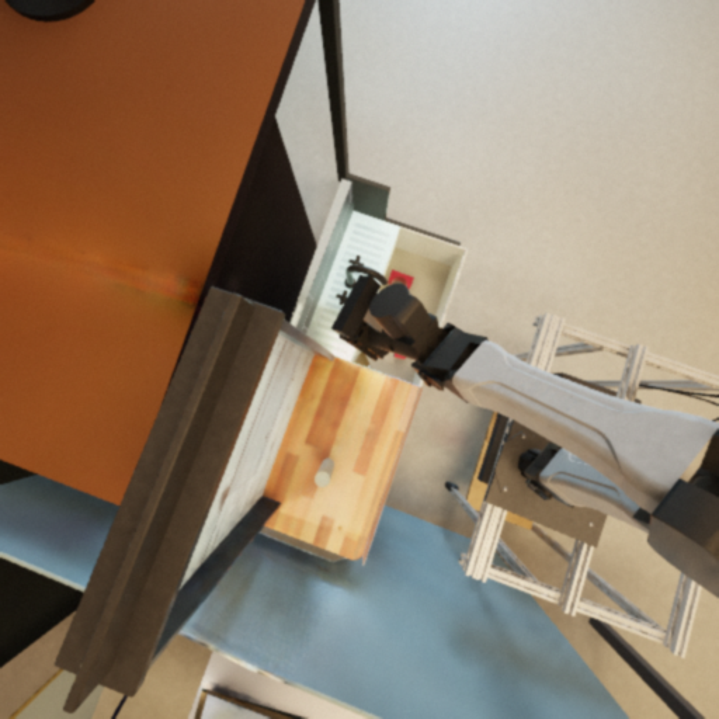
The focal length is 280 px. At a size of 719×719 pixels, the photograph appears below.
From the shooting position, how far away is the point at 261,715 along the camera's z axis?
0.398 metres

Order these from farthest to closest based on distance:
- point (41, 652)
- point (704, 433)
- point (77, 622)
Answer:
1. point (41, 652)
2. point (77, 622)
3. point (704, 433)

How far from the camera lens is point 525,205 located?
47.73 inches

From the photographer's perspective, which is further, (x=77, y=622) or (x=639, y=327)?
(x=639, y=327)

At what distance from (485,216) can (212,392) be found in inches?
53.36

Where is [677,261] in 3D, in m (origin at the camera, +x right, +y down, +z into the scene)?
(1.373, -0.421, 1.187)

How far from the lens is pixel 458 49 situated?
4.189 feet

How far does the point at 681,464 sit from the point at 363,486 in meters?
0.511

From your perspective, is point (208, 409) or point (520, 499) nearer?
point (208, 409)

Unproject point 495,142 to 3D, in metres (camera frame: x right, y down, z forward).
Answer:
(0.610, -0.976, 1.238)

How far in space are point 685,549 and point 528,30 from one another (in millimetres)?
2078

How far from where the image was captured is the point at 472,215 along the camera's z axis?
1210 millimetres

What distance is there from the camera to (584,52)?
1.272 meters

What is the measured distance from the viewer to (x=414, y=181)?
1224 mm

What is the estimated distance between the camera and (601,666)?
3.467ft

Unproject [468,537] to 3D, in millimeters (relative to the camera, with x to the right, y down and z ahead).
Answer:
(435, 709, 1099)

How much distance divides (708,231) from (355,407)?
1767mm

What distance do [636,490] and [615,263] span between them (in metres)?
1.451

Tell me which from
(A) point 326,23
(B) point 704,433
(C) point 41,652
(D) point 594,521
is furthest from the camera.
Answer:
(C) point 41,652

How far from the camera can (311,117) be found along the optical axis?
1.253 m

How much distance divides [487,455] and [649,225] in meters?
1.423

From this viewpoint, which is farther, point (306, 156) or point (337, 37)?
point (306, 156)

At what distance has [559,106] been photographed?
4.103 feet
